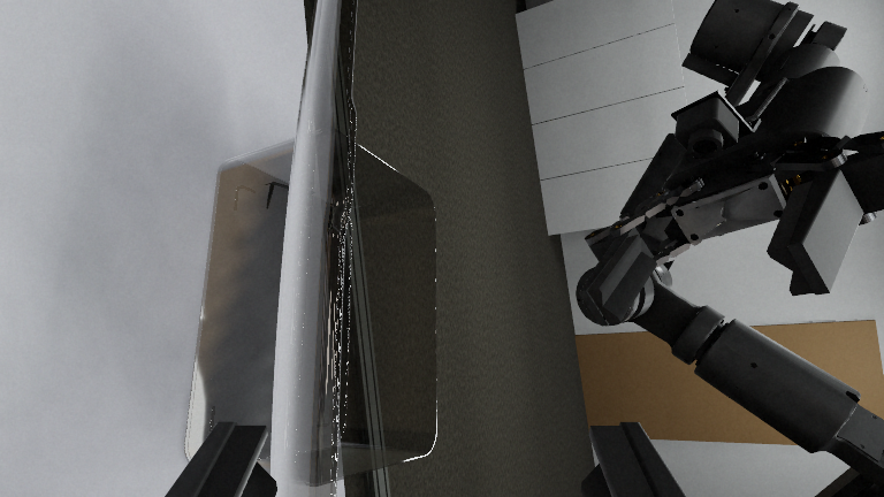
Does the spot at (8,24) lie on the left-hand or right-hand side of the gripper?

Left

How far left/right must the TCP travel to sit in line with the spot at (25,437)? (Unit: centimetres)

20.4 centimetres to the left

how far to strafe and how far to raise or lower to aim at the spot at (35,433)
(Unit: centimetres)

20.3 centimetres to the left, then 8.5 centimetres down

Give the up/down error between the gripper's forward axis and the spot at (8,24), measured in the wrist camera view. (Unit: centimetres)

10.6 centimetres up

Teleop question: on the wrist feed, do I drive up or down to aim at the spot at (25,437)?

Down

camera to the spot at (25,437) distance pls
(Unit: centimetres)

24.5 centimetres

